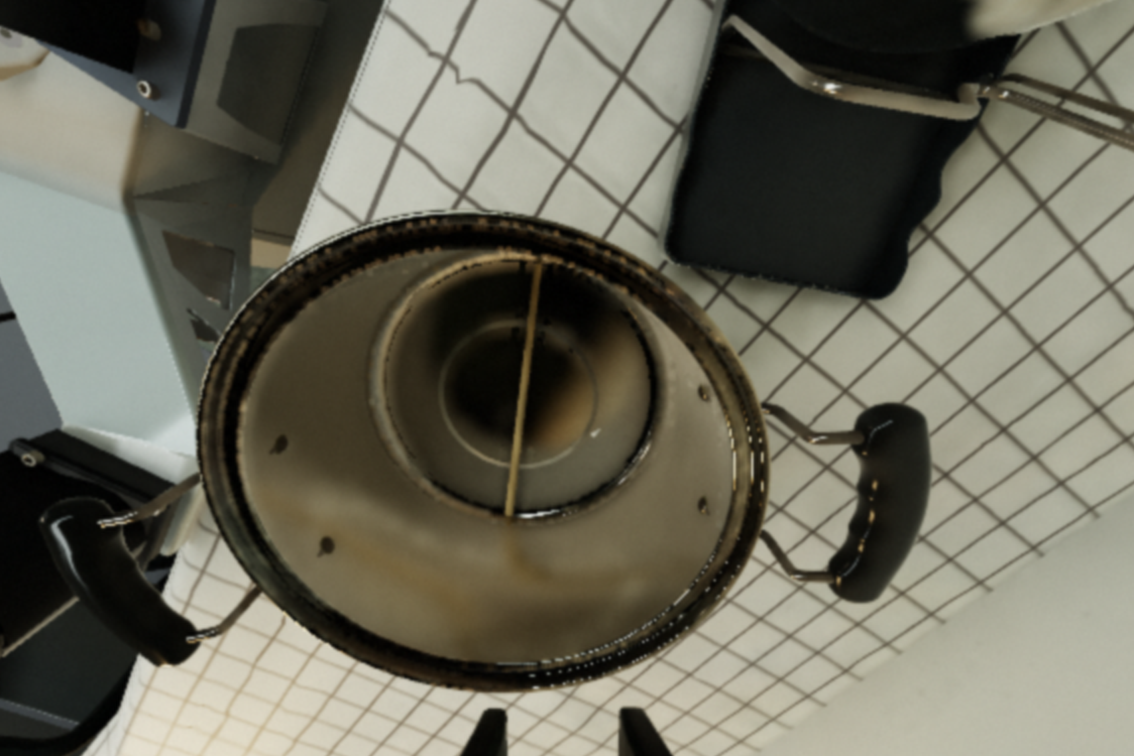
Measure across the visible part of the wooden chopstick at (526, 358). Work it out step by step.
Physical span ≈ 18.1 cm
Edges: (509, 515), (537, 264)
Apparent span = √((537 - 509)² + (515 - 264)²) = 253 px
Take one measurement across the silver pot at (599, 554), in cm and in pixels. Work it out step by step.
Physical span ≈ 26.1 cm
Edges: (196, 427), (931, 488)
Apparent span = √((931 - 196)² + (488 - 427)²) = 738 px
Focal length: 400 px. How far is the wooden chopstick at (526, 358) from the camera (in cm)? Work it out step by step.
Distance from the camera = focal length × physical span / apparent span = 400 × 18.1 / 253 = 28.6 cm
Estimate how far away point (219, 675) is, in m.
0.400
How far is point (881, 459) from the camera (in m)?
0.126
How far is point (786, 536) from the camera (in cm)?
33.0
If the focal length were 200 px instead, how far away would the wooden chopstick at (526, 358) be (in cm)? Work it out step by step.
Distance from the camera = focal length × physical span / apparent span = 200 × 18.1 / 253 = 14.3 cm
